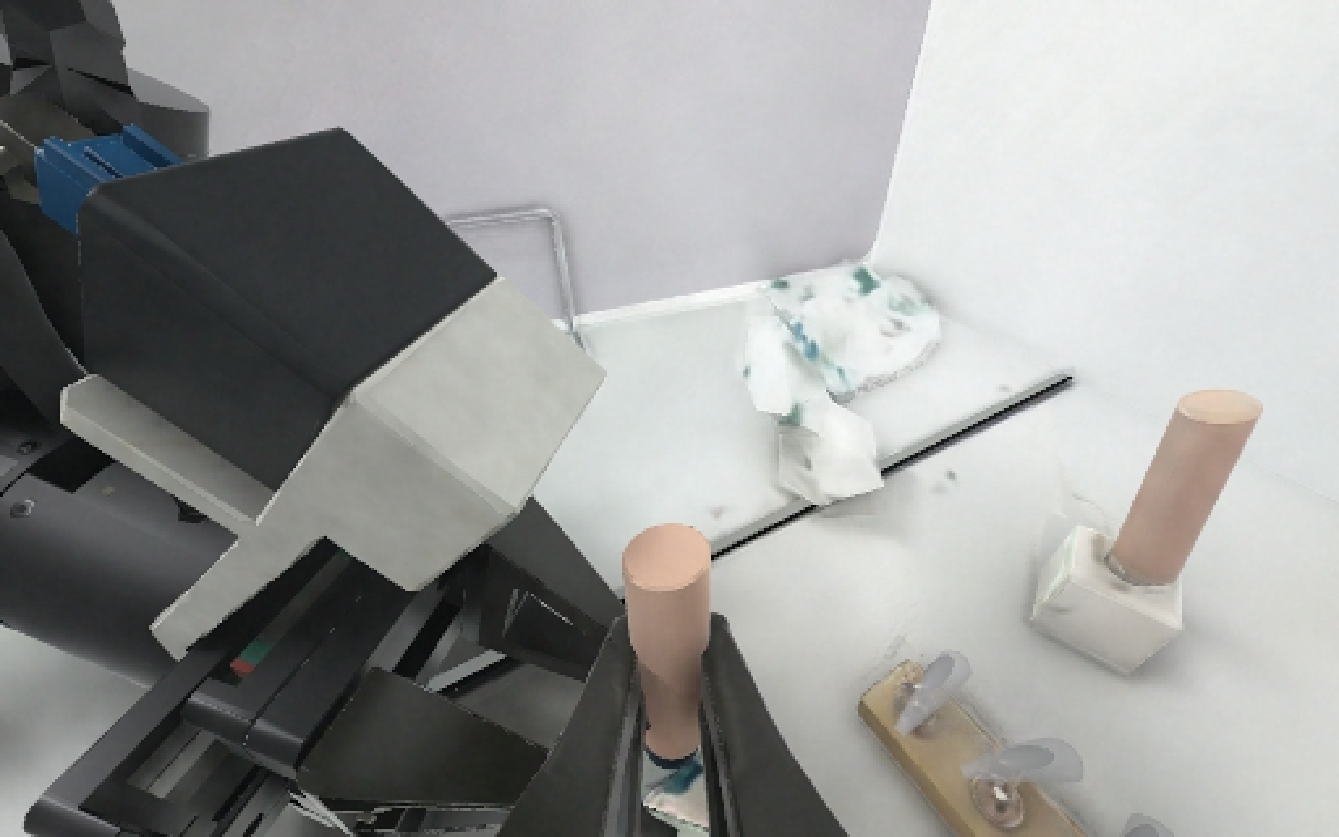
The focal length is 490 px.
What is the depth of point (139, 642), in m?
0.098
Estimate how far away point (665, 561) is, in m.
0.072
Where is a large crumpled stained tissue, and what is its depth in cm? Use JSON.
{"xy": [843, 354], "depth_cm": 28.0}
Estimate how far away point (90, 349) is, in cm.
5.3
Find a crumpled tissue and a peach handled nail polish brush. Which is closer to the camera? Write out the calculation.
Crumpled tissue: at (812, 456), depth ~ 21.0 cm
Peach handled nail polish brush: at (676, 558), depth ~ 7.3 cm
Depths: 7.3 < 21.0
Closer to the camera: peach handled nail polish brush
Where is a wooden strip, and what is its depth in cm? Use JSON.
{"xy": [997, 788], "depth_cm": 12.2}
